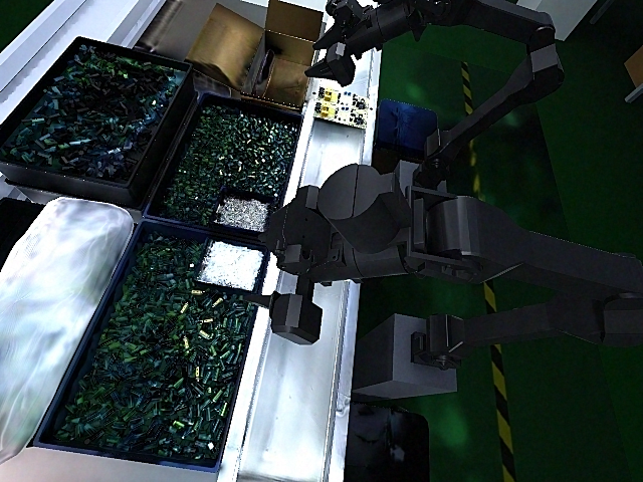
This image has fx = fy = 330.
Which is nearer to the camera, would you say: pixel [199, 55] or the metal rail seen at [240, 411]?
=> the metal rail seen at [240, 411]
From the camera, how far is the dark blue capacitor bin seen at [67, 388]? (Unit: inches)
=> approximately 21.2 inches
For this image, determine the depth of pixel [465, 178]. (Unit: inches)
=> approximately 76.3 inches
